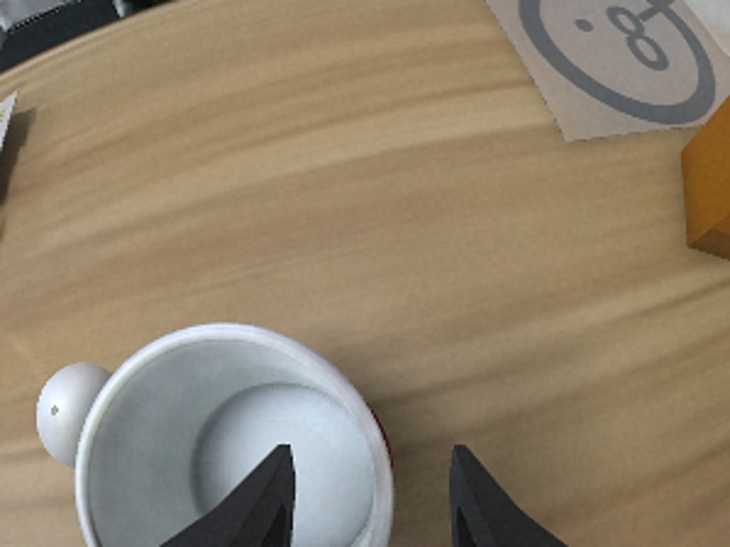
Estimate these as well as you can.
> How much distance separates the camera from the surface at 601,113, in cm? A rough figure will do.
Roughly 26 cm
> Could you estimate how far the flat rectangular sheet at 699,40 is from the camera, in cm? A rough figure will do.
Roughly 30 cm
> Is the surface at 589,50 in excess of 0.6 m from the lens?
Nope
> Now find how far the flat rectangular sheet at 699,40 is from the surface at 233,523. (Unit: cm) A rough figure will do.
Roughly 44 cm
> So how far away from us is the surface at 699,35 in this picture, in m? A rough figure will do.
Roughly 0.30 m
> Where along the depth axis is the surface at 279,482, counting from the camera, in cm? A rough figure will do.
Roughly 10 cm
